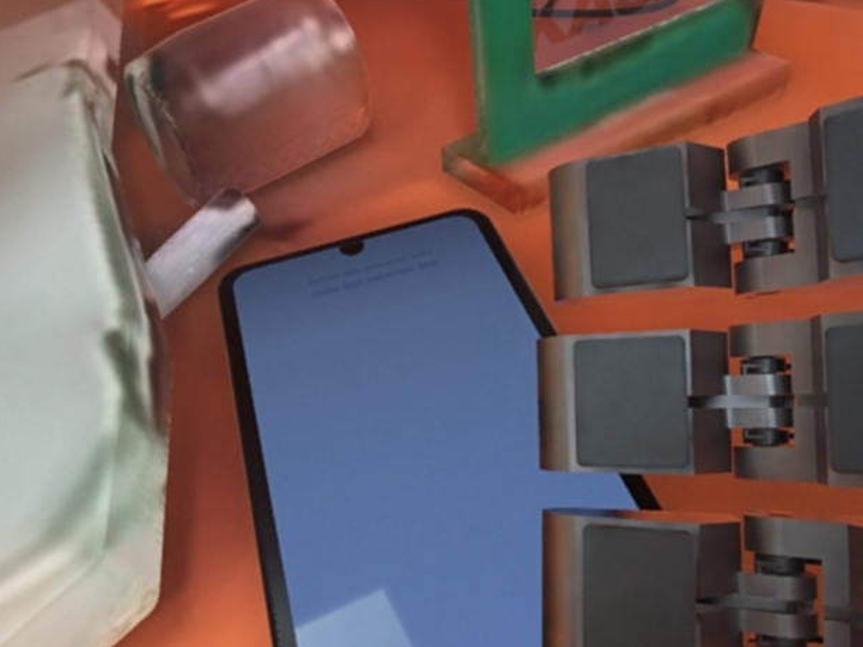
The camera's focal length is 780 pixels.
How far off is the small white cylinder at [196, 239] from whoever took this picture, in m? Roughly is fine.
0.23 metres

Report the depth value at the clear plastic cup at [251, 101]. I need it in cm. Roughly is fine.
23 centimetres

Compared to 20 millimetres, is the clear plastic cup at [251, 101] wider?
Yes

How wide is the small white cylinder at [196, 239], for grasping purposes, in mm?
15 millimetres

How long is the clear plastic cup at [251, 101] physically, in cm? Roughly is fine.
8 centimetres

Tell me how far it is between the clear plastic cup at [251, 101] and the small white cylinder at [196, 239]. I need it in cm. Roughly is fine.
4 centimetres

